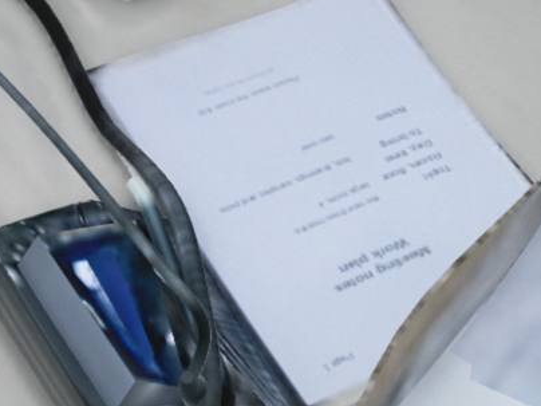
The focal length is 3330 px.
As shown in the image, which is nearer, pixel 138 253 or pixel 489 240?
pixel 489 240

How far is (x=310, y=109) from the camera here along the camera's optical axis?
2.141 m

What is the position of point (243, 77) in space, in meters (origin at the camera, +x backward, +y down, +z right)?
(-2.156, -0.082, -0.018)

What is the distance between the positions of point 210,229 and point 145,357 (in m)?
0.157

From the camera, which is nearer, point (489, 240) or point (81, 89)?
point (489, 240)

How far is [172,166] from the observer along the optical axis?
2102 millimetres

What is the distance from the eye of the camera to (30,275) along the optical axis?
1.980m

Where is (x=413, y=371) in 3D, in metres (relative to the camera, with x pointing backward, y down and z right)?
(-1.788, 0.091, 0.077)

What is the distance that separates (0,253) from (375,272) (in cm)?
23.6

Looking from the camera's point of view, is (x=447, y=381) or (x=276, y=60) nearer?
(x=447, y=381)

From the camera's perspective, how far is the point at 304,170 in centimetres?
210.6

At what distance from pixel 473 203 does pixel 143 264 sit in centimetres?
23.4

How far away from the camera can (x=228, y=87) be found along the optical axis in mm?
2149

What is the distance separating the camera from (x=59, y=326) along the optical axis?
195.7 cm

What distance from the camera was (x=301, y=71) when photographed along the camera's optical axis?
216.2cm

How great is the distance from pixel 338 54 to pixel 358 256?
173mm

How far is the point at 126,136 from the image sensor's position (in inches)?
83.33
